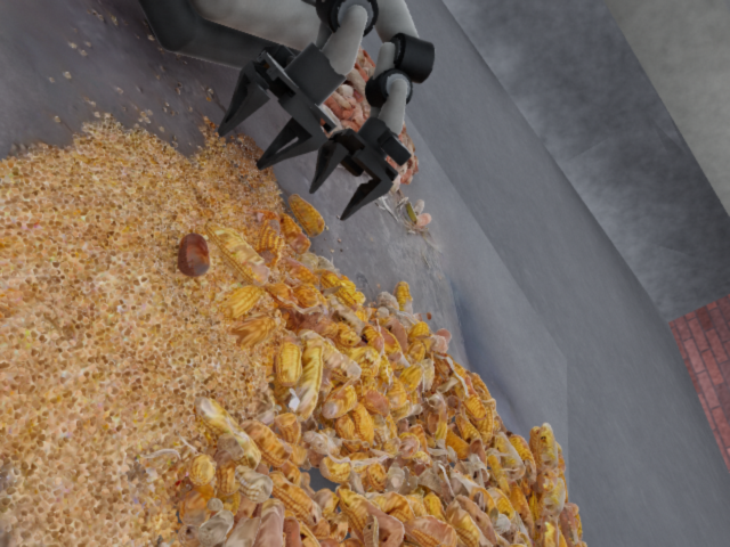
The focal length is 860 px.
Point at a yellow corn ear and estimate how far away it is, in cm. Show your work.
Location: (248, 262)
Opposite edges: (209, 224), (266, 281)
Apparent size = √((266 - 209)² + (281 - 224)²) = 81 px
Real size ≈ 10.7 cm
Depth = focal length · real size / apparent size = 860 · 10.7 / 81 = 113.6 cm
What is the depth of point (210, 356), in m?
0.987
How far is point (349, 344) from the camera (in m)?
1.222
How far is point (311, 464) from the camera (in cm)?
112.1
